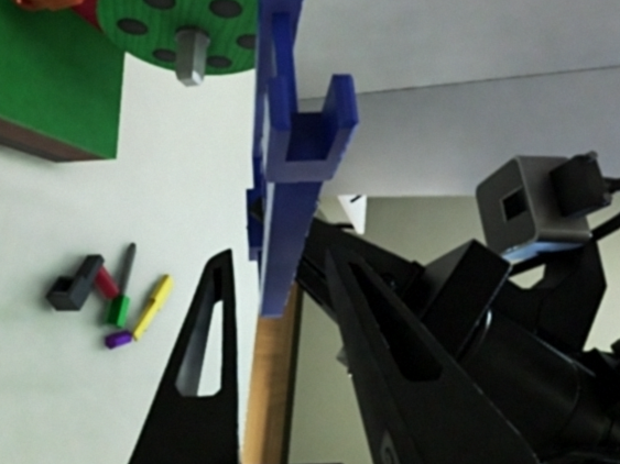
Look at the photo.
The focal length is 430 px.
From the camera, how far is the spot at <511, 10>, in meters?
0.54 meters
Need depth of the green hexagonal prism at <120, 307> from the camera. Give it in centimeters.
31 centimeters
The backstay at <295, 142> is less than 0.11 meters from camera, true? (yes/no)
yes
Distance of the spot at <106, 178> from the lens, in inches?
12 inches
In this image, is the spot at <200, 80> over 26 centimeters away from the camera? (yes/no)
no
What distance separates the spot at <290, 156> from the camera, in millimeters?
79 millimeters
